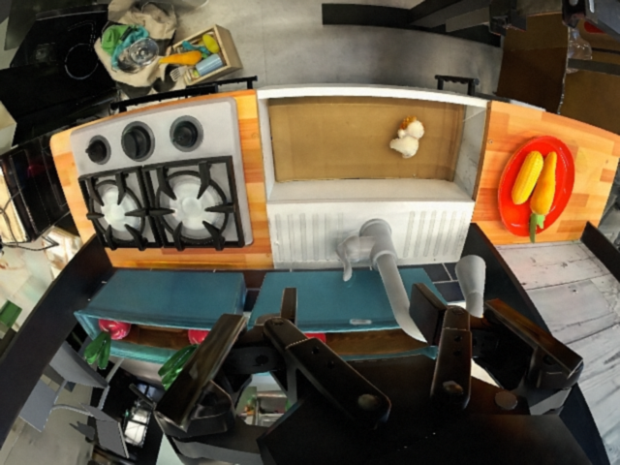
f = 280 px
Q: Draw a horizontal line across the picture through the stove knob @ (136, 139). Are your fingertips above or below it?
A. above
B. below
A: B.
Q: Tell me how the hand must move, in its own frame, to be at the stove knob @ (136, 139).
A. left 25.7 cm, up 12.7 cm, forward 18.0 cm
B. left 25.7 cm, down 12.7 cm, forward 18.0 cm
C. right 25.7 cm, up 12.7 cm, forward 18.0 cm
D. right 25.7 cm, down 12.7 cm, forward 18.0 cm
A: A.
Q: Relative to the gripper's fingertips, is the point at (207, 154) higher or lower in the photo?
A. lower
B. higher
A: B.
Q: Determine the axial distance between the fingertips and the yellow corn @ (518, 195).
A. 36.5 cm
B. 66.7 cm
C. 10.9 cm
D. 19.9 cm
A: D.
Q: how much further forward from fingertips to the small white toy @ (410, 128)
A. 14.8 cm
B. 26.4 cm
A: B.
